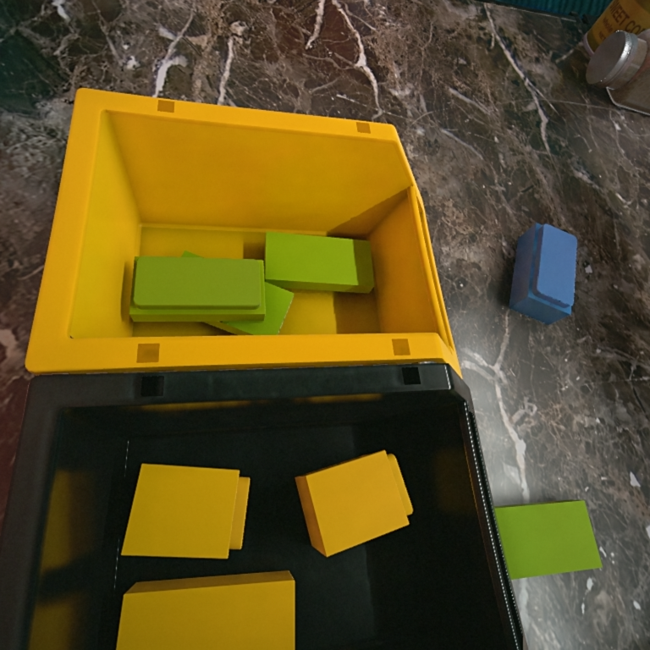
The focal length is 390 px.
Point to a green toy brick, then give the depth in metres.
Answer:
(300, 251), 0.224 metres

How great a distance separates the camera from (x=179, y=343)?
0.422 ft

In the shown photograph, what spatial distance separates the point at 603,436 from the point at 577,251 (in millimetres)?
140

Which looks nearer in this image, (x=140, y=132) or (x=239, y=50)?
(x=140, y=132)

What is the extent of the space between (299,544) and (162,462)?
0.075 metres

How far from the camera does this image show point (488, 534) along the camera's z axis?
0.156 m

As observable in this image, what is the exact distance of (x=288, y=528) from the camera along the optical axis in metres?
0.183

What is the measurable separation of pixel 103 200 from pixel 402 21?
34.8 centimetres

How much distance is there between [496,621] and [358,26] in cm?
42.8

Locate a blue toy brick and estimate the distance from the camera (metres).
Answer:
[539,300], 0.247 metres

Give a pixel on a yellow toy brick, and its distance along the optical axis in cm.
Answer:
(184, 509), 15.0 cm

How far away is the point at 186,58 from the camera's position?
0.935 ft

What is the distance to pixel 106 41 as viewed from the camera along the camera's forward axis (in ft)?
0.900

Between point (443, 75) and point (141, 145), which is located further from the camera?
point (443, 75)

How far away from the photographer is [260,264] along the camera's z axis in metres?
0.205

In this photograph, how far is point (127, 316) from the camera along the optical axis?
198 millimetres

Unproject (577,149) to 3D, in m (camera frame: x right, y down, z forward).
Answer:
(0.226, -0.157, 0.347)

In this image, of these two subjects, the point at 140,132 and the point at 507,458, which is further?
the point at 507,458

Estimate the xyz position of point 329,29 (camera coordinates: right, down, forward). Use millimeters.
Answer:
(4, -255, 333)

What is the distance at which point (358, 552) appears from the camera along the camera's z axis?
186 millimetres
